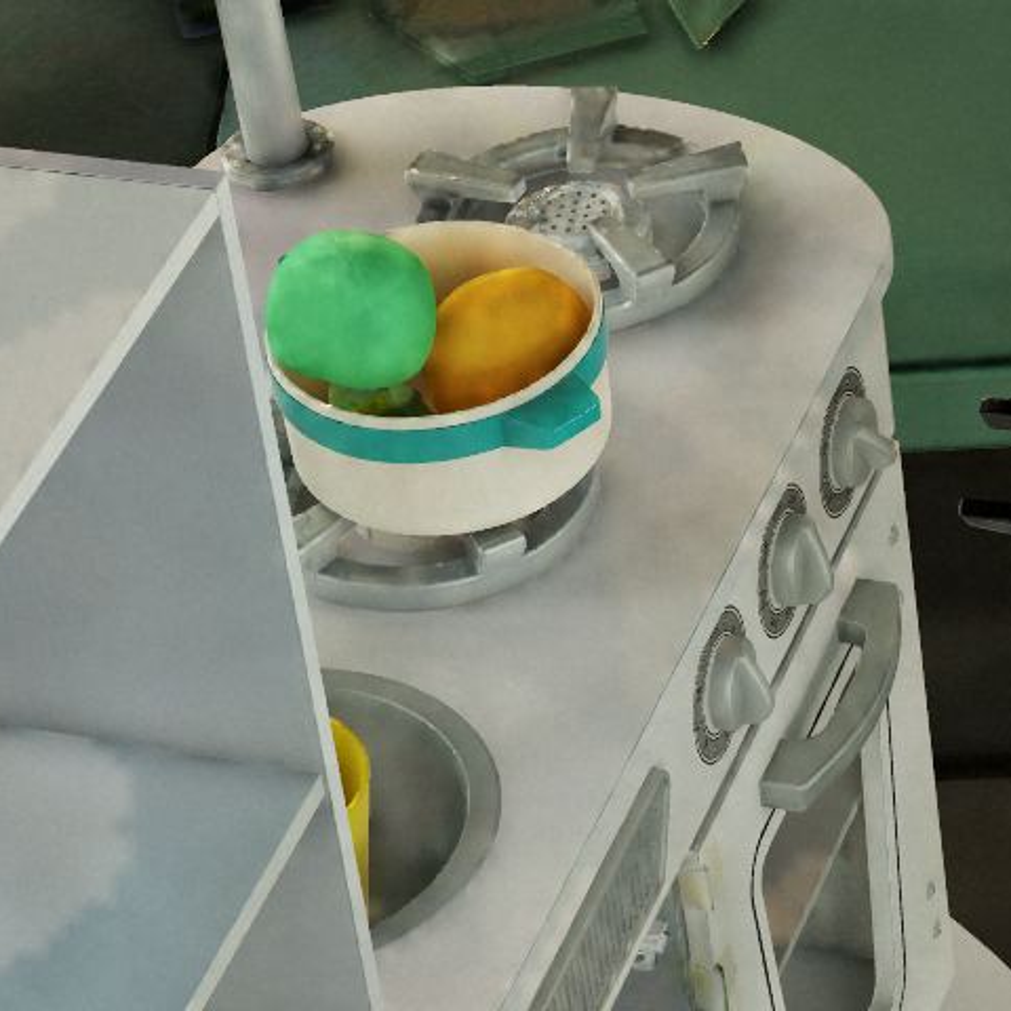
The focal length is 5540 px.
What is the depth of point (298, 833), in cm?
170.1
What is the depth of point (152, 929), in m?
1.665
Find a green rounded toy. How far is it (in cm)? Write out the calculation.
Location: (361, 285)
Edges: (270, 287), (435, 329)
Apparent size = sqrt((435 - 270)^2 + (329 - 287)^2) = 170 px
Physical size: about 6.1 cm
Distance from the camera = focal length * physical size / apparent size = 5540 * 6.1 / 170 = 198.8 cm
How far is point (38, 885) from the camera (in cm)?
168.8
